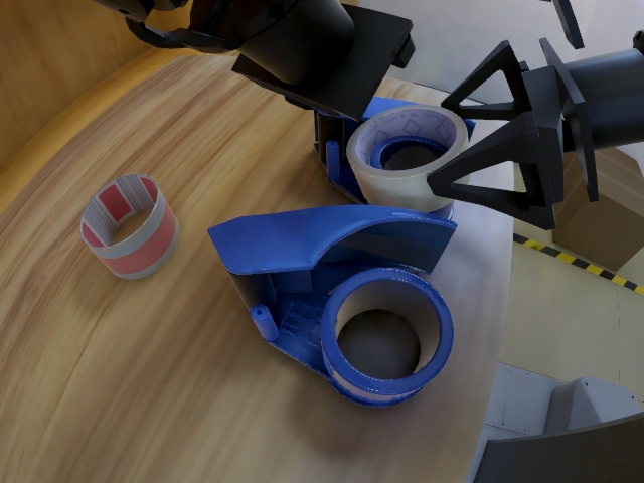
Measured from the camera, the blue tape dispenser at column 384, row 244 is 0.22 m away.
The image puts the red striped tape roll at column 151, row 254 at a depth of 0.23 m.
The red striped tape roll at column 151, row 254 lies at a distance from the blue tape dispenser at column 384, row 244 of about 0.18 m.
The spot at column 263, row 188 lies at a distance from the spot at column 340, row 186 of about 0.07 m.
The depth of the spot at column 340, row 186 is 0.28 m.
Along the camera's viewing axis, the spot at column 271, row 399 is 0.18 m out.
